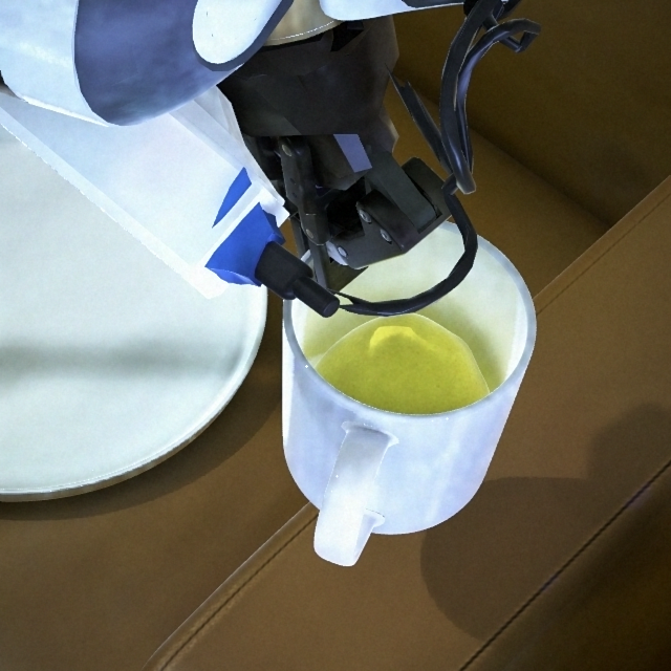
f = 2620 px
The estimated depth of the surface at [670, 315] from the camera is 115.3 centimeters.
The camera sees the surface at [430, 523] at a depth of 99.4 centimeters.
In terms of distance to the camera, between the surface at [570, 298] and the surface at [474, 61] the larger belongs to the surface at [570, 298].
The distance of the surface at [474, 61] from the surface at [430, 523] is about 28.3 centimeters.
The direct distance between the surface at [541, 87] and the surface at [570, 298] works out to 34.6 centimeters.
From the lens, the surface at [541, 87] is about 148.1 centimeters away.
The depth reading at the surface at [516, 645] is 106.3 centimeters.
